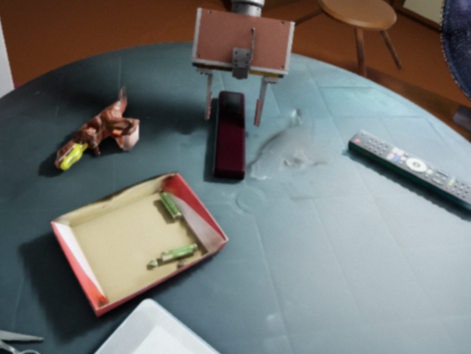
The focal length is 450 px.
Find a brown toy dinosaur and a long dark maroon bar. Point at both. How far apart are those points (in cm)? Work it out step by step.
Brown toy dinosaur: at (89, 132), depth ≈ 64.6 cm
Long dark maroon bar: at (231, 170), depth ≈ 64.5 cm
Gap in the image plane ≈ 21.3 cm
Depth gap = 64.6 − 64.5 = 0.1 cm
Distance = √(gap in the image plane² + depth gap²) = √(21.3² + 0.1²) = 21.3 cm
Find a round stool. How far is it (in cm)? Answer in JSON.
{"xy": [359, 10], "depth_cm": 180.8}
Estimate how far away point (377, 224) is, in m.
0.631
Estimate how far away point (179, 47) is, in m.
0.916
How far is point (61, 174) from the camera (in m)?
0.613
